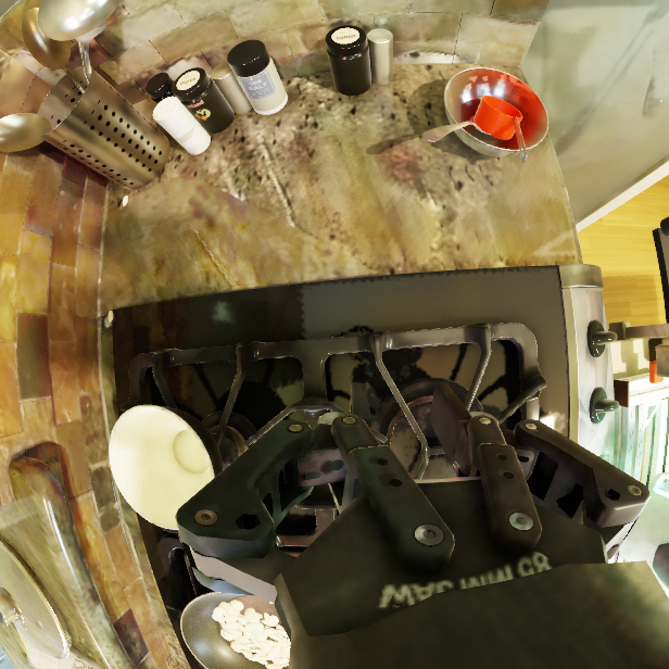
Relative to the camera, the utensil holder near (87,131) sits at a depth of 11 in.
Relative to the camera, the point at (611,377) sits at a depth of 14 in.
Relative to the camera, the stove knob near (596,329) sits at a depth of 13 in.
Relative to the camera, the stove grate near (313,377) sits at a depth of 13 in.
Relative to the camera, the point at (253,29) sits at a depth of 12 in.
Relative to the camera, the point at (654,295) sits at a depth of 43 in.
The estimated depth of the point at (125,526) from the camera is 16 in.
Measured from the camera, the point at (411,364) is 14 in away.
